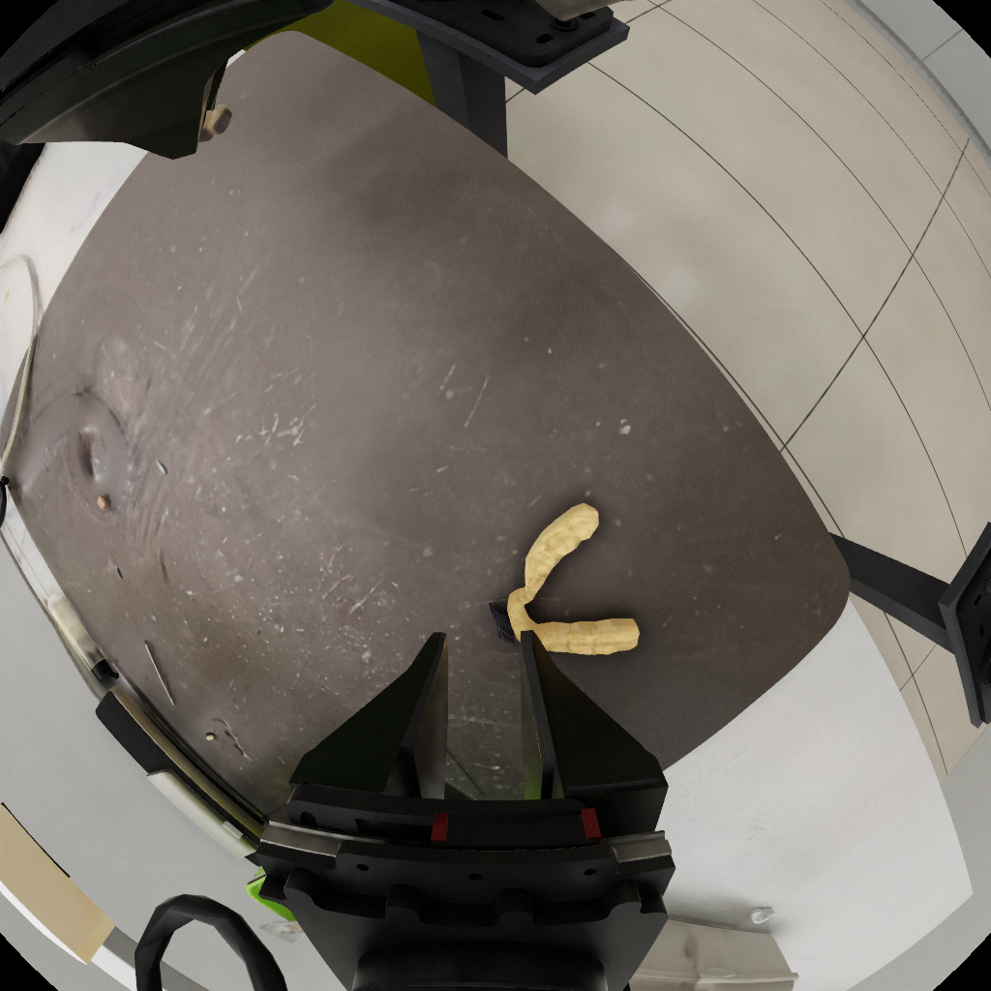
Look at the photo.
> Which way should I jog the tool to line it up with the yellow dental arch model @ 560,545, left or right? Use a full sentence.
To bring the tool in line with the yellow dental arch model @ 560,545, nudge it right.
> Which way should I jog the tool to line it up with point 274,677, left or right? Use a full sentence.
To bring the tool in line with point 274,677, nudge it left.
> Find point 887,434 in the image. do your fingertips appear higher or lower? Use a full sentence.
The fingertips are lower in the image.
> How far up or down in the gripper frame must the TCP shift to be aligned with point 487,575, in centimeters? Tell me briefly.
Move the gripper 1.6 cm up.
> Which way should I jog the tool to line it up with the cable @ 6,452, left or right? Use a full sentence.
To bring the tool in line with the cable @ 6,452, nudge it left.
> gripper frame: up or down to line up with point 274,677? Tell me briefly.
Shift down.
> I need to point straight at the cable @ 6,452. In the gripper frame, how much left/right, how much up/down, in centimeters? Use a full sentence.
Move the gripper 35.3 cm to the left and 8.4 cm up.
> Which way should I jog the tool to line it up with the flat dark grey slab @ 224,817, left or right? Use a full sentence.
To bring the tool in line with the flat dark grey slab @ 224,817, nudge it left.
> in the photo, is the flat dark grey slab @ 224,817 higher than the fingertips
No.
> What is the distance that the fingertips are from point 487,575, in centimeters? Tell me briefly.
Right now, point 487,575 is 5.1 cm from the gripper tips.
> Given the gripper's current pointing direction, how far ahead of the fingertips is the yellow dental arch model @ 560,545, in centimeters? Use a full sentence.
The approach-axis offset between the TCP and the yellow dental arch model @ 560,545 is 3.6 cm.
